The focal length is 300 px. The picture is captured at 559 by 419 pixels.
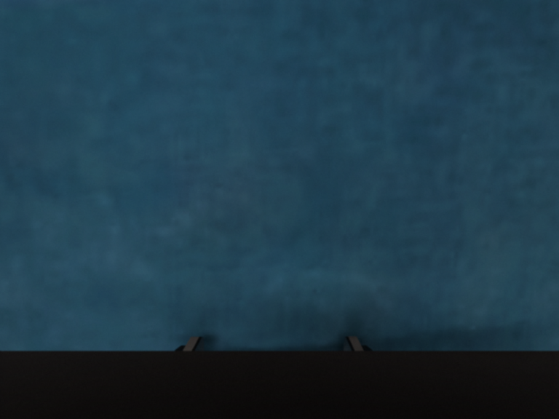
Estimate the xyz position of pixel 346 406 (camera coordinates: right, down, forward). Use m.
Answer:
(0.007, 0.020, 0.030)

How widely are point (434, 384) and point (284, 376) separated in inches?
0.65

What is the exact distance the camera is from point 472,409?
0.096ft

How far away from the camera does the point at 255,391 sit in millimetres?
32

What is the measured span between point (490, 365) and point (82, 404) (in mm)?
46

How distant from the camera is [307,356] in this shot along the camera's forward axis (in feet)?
0.126

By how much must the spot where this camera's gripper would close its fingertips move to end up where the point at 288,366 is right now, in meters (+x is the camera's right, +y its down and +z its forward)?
(0.004, -0.067, -0.151)

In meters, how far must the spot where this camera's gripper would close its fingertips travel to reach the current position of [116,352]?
0.164

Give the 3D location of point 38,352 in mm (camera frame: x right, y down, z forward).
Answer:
(-32, 19, 39)

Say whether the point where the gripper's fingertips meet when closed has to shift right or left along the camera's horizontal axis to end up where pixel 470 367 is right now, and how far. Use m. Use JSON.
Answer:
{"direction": "right", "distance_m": 0.027}

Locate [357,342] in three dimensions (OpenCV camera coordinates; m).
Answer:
(0.044, 0.076, 0.171)

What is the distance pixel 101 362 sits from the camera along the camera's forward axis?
0.122ft

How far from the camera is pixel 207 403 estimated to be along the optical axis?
0.030 meters

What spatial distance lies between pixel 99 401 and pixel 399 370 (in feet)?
0.109

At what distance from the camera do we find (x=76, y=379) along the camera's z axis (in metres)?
0.034

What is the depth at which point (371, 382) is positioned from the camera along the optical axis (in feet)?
0.109

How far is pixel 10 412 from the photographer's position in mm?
29

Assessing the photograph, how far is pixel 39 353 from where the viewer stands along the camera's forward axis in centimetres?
3.9

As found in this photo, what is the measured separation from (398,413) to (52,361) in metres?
0.041

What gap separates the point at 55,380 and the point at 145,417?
0.045ft
